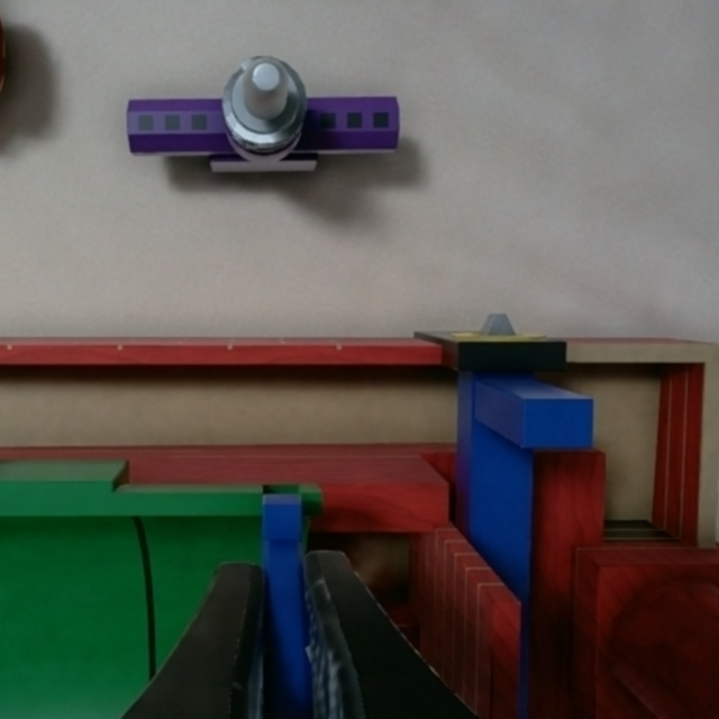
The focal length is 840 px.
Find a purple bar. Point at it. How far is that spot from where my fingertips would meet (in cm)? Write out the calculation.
Where the fingertips would meet: at (282, 607), depth ≈ 12.5 cm
Purple bar: at (270, 126), depth ≈ 19.6 cm
Ahead = object depth - fingertip depth = 19.6 - 12.5 = 7.1 cm
Right of the fingertips ≈ -0.2 cm
Down from the fingertips ≈ -9.1 cm
Straight-line distance = sqrt(ahead^2 + right^2 + down^2) = sqrt(7.1^2 + (-0.2)^2 + (-9.1)^2) = 11.5 cm
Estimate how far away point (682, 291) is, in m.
0.257
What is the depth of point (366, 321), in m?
0.256
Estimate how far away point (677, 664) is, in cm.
18.7
